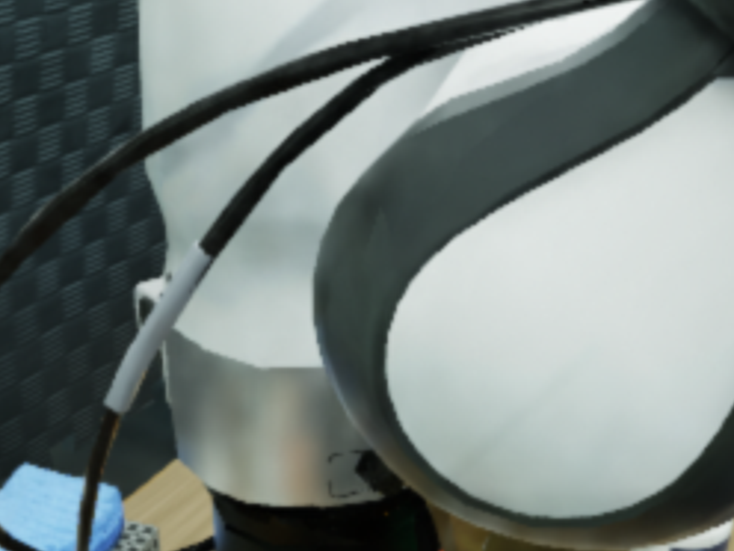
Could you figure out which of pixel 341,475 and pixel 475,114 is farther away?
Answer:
Pixel 341,475.
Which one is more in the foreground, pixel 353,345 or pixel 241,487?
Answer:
Pixel 353,345.
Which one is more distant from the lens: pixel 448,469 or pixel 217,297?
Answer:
Pixel 217,297.
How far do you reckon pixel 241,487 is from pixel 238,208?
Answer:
0.118 metres.
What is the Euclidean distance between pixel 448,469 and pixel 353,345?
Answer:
0.030 metres.
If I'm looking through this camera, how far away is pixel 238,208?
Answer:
0.310 metres.
